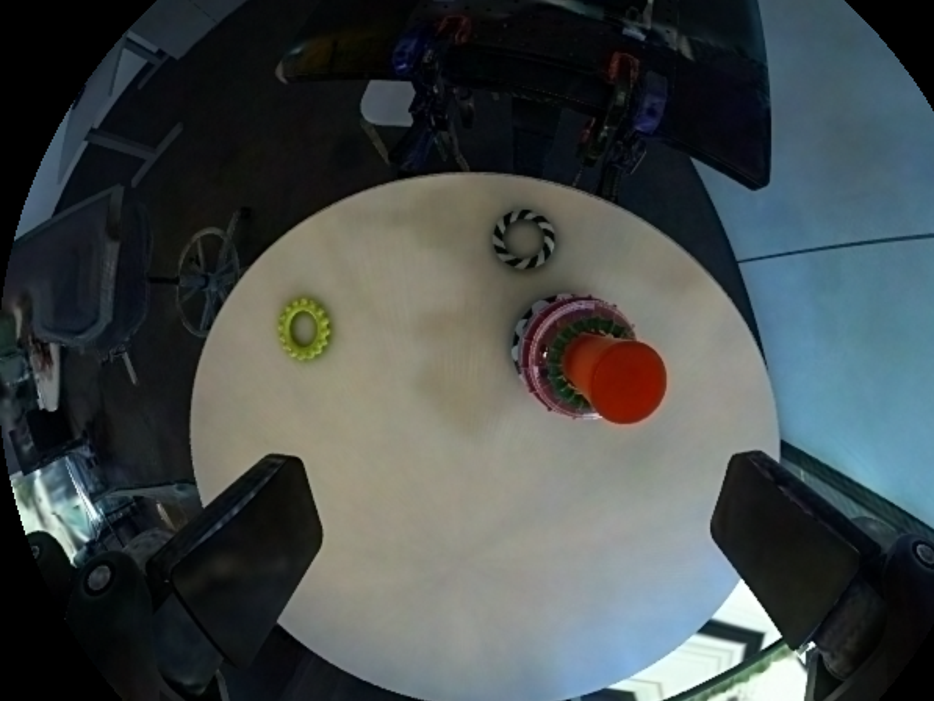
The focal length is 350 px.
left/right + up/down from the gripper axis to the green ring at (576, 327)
Right 1.7 inches, up 0.6 inches
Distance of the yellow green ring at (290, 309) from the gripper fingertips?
About 14.3 inches
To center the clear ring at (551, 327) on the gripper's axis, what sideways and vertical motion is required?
Right 1.1 inches, up 0.5 inches
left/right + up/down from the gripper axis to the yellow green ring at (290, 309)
Left 9.4 inches, up 1.0 inches
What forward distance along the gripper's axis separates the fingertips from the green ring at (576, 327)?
About 5.7 inches
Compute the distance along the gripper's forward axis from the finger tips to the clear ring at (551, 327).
About 6.2 inches
